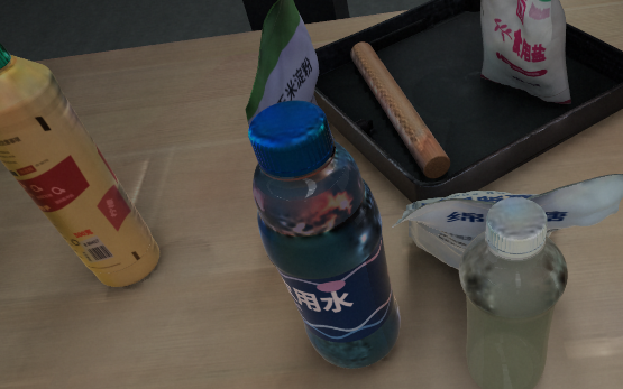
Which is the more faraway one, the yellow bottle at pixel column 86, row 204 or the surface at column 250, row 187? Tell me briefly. the surface at column 250, row 187
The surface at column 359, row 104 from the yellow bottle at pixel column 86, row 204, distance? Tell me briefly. That's roughly 12.1 inches.
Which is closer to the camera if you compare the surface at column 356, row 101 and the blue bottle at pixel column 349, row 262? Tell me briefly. The blue bottle at pixel column 349, row 262 is closest.
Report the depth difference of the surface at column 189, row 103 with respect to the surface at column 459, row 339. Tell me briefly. It's 12.2 inches farther away.
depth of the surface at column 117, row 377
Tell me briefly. Roughly 18.0 inches.
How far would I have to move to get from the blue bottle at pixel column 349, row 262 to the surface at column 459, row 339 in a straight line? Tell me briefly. 5.6 inches
